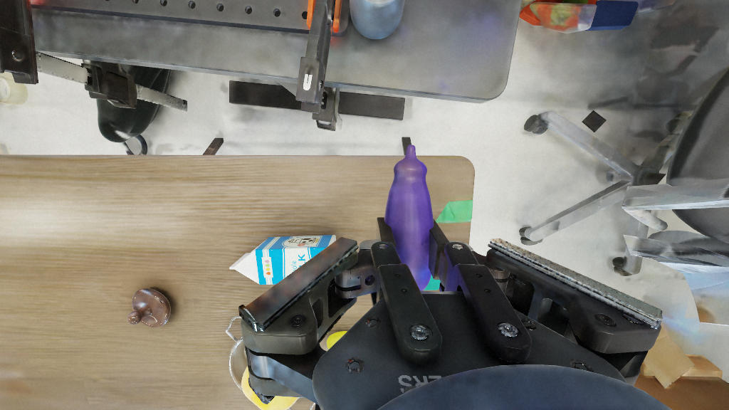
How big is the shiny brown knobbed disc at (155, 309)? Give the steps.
Real size ≈ 4.9 cm
Endpoints: (131, 303), (170, 314)
Apparent size = √((170 - 131)² + (314 - 303)²) = 41 px
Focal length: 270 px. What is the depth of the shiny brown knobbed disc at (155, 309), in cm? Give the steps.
Depth = focal length × real size / apparent size = 270 × 4.9 / 41 = 32.3 cm
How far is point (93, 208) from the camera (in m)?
0.312
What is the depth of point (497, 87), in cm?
26.1
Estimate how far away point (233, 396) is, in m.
0.354
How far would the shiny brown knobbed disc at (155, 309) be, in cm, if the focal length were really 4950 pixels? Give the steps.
Depth = focal length × real size / apparent size = 4950 × 4.9 / 41 = 591.6 cm
